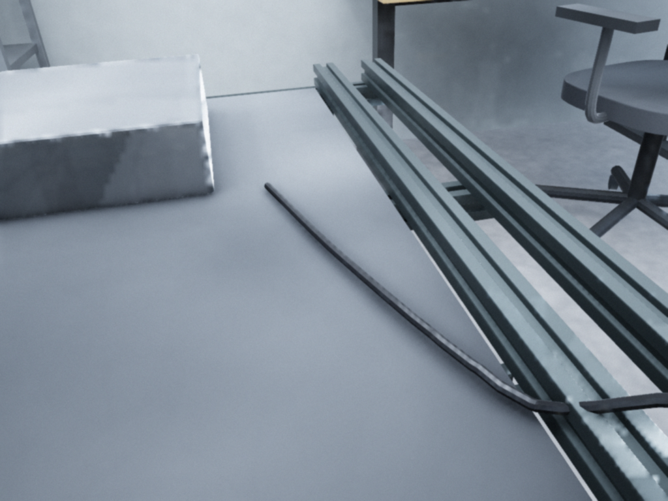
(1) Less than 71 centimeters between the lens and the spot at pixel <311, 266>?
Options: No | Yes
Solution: Yes
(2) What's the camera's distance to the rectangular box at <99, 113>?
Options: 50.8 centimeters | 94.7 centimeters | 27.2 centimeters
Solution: 50.8 centimeters
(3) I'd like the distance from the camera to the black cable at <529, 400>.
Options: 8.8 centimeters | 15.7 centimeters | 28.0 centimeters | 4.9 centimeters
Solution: 28.0 centimeters
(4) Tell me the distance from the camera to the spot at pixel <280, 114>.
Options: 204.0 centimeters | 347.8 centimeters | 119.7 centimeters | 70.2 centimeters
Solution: 70.2 centimeters
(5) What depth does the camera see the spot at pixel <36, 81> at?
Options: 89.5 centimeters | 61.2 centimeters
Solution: 61.2 centimeters
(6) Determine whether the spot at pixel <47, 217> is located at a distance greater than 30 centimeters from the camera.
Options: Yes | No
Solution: Yes
